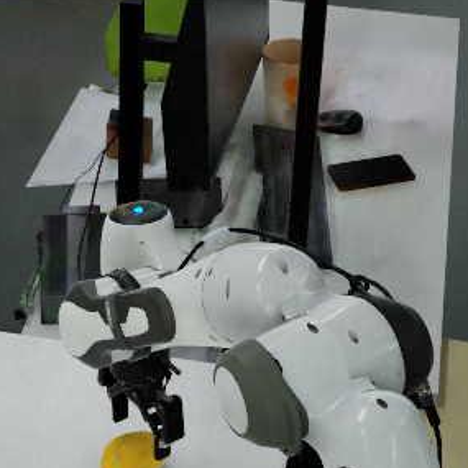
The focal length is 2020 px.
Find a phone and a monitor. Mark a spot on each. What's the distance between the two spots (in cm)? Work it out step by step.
Phone: pixel (345, 178), depth ≈ 329.6 cm
Monitor: pixel (232, 43), depth ≈ 312.3 cm
Offset across the image ≈ 27.5 cm
Depth offset = 329.6 - 312.3 = 17.3 cm
Total distance = √(offset across the image² + depth offset²) = √(27.5² + 17.3²) = 32.5 cm
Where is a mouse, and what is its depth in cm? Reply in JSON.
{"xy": [355, 120], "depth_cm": 342.4}
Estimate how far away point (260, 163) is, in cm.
332.4
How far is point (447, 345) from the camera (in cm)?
296.1
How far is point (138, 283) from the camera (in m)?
2.289
